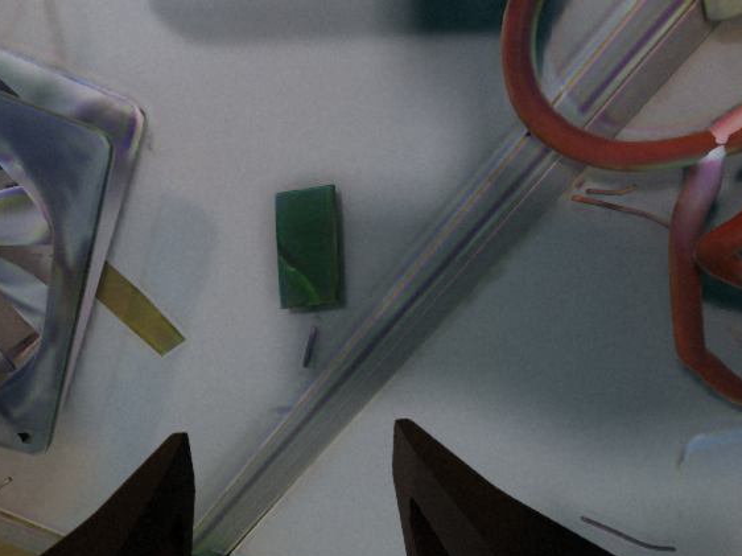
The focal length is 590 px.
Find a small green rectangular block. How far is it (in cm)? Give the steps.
Position in the image: (309, 205)
Edges: (277, 248), (336, 245)
Size in pixels = sqrt((336 - 277)**2 + (248 - 245)**2) = 59 px
Real size ~ 2.1 cm
Depth = focal length * real size / size in pixels = 590 * 2.1 / 59 = 21.0 cm
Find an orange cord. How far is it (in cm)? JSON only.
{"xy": [740, 135], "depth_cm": 18.4}
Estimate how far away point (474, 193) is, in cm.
20.4
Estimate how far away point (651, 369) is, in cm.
23.7
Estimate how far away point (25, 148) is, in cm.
16.1
